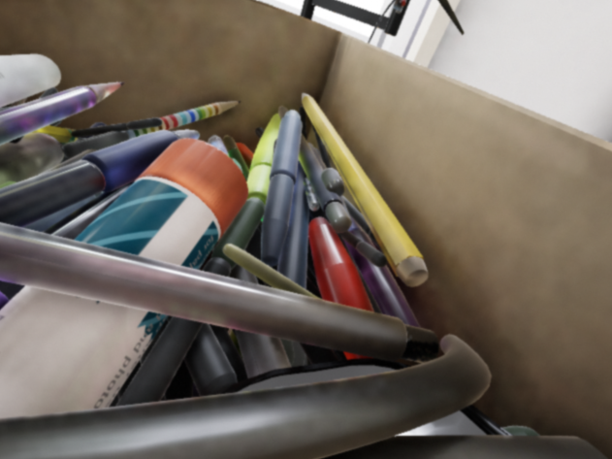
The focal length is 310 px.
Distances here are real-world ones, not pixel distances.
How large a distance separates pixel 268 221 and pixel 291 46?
14.6 centimetres

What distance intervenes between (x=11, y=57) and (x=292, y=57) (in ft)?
0.45

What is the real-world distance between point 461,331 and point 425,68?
88 mm

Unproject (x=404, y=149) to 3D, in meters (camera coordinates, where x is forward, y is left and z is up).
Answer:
(0.112, -0.036, 0.029)

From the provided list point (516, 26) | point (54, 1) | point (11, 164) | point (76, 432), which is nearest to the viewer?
point (76, 432)

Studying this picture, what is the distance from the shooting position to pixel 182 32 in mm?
177

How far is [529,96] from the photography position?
4.742ft

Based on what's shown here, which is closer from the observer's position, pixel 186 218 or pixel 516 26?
pixel 186 218

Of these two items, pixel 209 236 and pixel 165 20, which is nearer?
pixel 209 236

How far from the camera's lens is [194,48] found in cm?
18.2

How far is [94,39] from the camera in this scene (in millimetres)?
171

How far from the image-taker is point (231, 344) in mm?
83

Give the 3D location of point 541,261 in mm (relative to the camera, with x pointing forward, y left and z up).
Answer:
(62, -48, -7)

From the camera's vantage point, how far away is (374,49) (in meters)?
0.14

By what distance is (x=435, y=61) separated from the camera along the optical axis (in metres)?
1.37

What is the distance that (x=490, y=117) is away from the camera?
0.08 meters

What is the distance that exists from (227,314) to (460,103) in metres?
0.09
